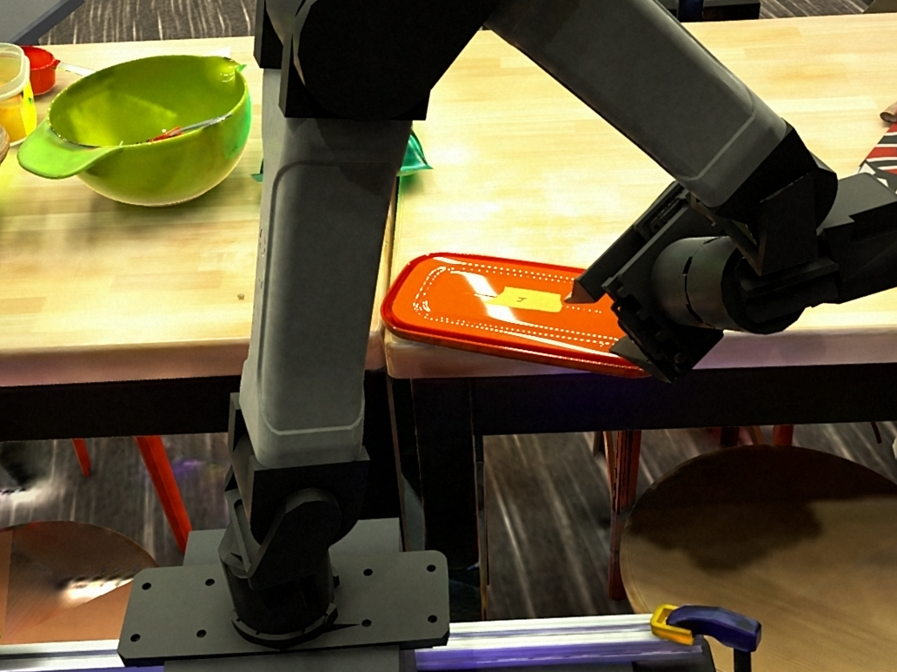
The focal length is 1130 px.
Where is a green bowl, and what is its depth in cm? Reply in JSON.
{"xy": [99, 112], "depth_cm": 110.6}
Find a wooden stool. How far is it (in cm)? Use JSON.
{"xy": [746, 511], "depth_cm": 115.3}
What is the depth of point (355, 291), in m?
0.54
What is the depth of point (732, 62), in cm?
124.6
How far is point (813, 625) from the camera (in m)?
1.04
